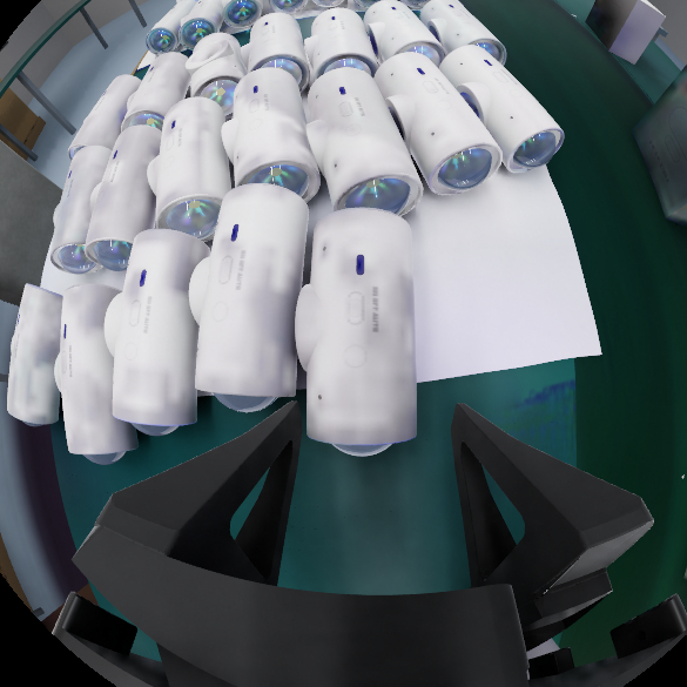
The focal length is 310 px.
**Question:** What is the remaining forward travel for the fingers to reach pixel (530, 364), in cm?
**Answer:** approximately 5.0 centimetres

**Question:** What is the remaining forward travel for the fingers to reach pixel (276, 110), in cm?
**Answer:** approximately 9.0 centimetres

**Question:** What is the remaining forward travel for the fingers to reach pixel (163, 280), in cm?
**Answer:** approximately 3.4 centimetres

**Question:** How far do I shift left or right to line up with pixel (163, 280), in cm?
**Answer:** left: 10.2 centimetres

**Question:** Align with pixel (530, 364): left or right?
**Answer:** right

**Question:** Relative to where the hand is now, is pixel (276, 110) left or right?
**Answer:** left

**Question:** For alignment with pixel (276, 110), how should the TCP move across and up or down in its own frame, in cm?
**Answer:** left: 5.7 centimetres, up: 12.6 centimetres

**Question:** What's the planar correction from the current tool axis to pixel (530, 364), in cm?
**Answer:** right: 8.7 centimetres, down: 1.1 centimetres

